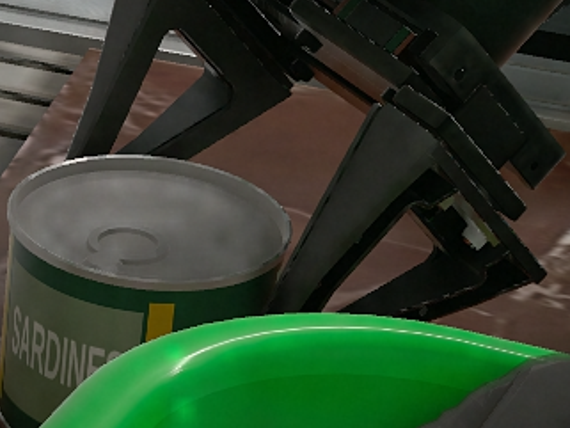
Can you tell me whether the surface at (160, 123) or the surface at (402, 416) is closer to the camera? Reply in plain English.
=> The surface at (402, 416) sits closer.
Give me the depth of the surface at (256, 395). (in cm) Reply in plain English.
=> Estimated at 59.0 cm.
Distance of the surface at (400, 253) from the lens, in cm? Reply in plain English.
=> Close to 86.0 cm.
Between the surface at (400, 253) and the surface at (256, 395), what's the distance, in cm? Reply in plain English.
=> approx 27.5 cm
